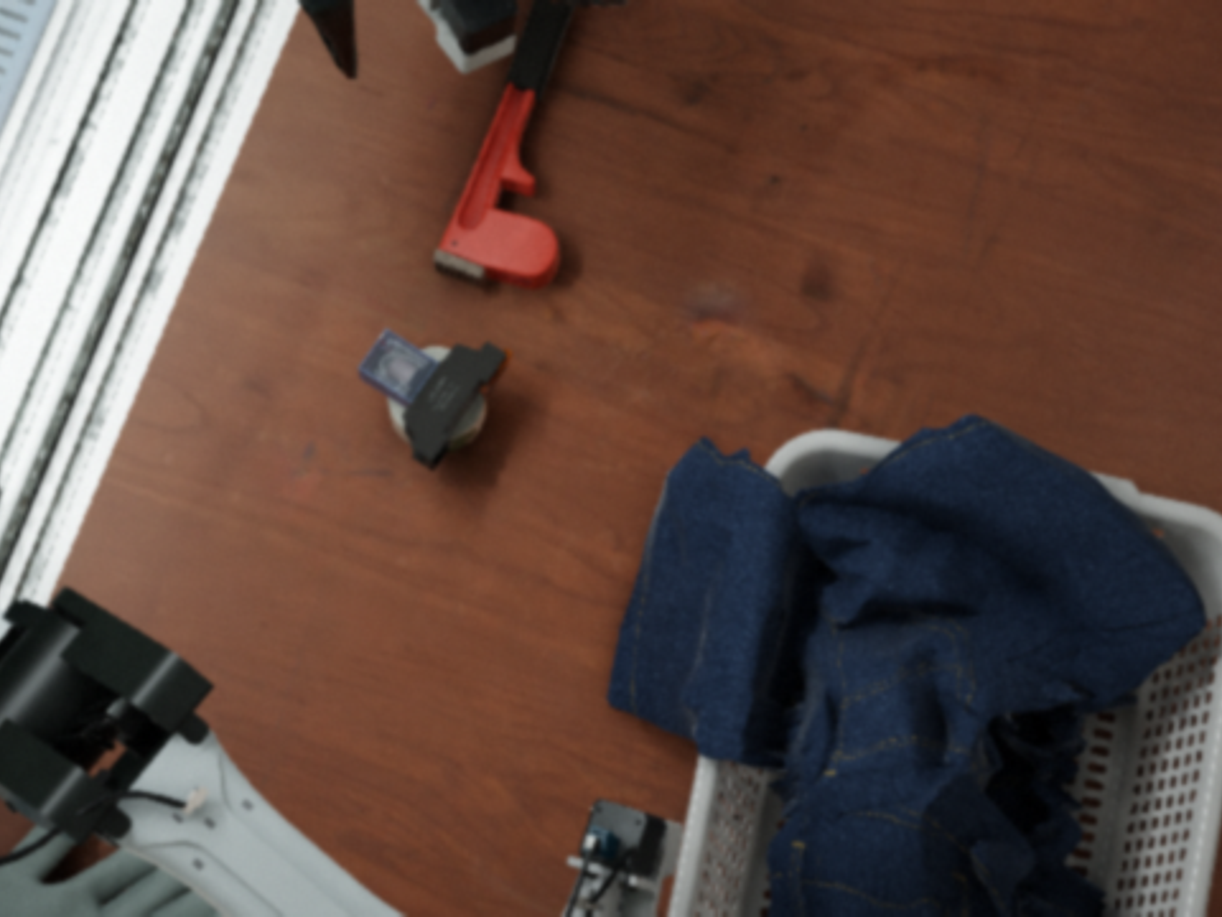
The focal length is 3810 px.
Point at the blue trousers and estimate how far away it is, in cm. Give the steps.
Position in the image: (882, 699)
Opposite edges: (614, 666), (1158, 666)
Size in the image = 1158 - 614 = 544 px
True size ≈ 29.4 cm
Depth = focal length × true size / size in the image = 3810 × 29.4 / 544 = 205.9 cm
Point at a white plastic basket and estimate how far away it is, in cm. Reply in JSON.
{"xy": [1218, 556], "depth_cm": 200.3}
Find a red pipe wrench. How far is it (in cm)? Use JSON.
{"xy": [497, 240], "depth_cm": 211.0}
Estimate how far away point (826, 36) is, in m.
2.17
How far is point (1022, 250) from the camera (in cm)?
214.1
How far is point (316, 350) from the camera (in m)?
2.11
